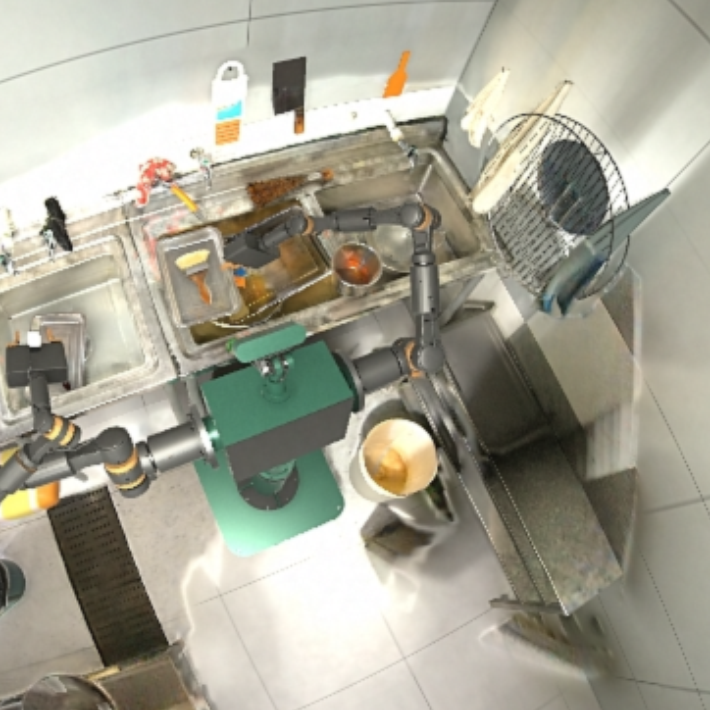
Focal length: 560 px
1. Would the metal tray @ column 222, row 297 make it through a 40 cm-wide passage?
yes
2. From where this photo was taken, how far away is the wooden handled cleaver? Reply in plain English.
Somewhere near 152 cm.
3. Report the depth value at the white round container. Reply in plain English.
Around 245 cm.
